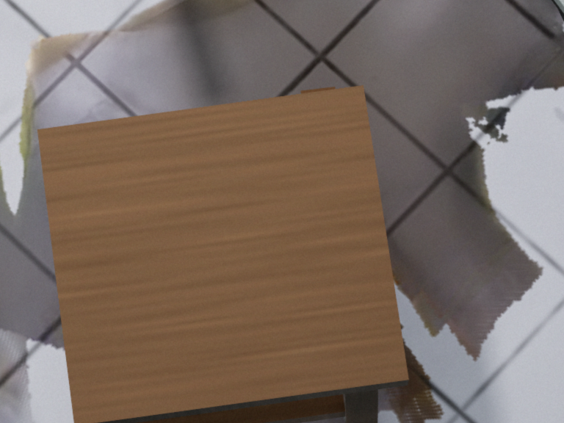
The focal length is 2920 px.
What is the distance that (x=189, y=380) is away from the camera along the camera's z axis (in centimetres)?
216.8

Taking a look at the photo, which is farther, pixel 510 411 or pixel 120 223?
pixel 510 411

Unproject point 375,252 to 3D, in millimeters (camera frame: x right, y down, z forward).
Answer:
(70, 31, 2193)

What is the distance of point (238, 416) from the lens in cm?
237.6

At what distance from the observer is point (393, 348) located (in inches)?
85.62

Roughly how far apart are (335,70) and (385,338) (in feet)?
1.400

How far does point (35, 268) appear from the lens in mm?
2498

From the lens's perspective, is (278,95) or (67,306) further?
(278,95)

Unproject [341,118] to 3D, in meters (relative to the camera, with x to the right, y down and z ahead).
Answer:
(0.045, -0.070, 2.218)

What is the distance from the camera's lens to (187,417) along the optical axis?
2.375 m

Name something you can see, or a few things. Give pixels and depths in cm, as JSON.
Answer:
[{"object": "wooden stool", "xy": [258, 205], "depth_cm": 220.2}]

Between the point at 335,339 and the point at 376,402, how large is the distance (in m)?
0.176

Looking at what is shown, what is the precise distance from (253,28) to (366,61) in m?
0.102

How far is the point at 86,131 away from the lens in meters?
2.215

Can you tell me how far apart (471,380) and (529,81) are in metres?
0.269

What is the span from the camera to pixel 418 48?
2.547 meters

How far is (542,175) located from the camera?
2519 millimetres
